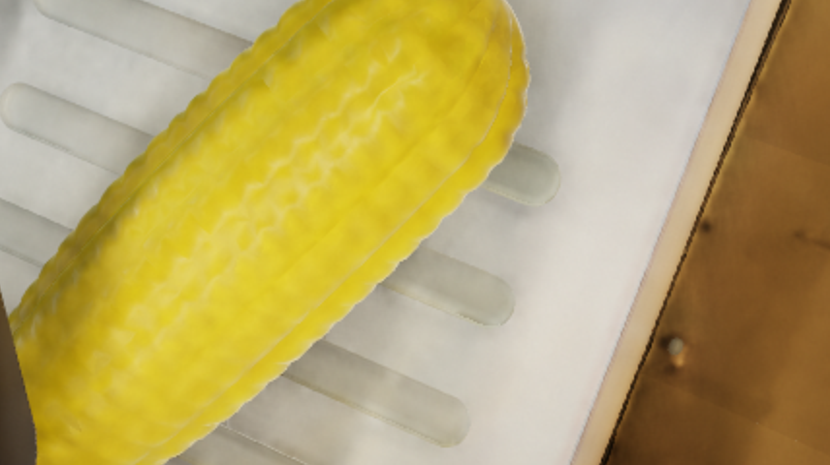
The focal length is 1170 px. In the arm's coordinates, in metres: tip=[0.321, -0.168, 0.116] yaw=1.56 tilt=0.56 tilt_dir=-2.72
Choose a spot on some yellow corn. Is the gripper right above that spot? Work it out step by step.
Yellow corn: at (317, 136)
Where the gripper would land: (561, 258)
Error right in the picture ≈ -0.022 m
Error up in the picture ≈ 0.016 m
Picture right, in the arm's axes = (cos(yaw), sin(yaw)) = (cos(1.56), sin(1.56)) = (0.011, 1.000)
Picture up, in the arm's axes = (-sin(yaw), cos(yaw)) = (-1.000, 0.011)
Move = error right · picture right + error up · picture up = -0.022 · (0.011, 1.000) + 0.016 · (-1.000, 0.011) = (-0.016, -0.022) m
Target = tip + move = (0.321, -0.168) + (-0.016, -0.022) = (0.305, -0.190) m
Length of the move = √((-0.016)² + (-0.022)²) = 0.027 m
Lined up (within 0.02 m)? 0.027 ≥ 0.02, so no
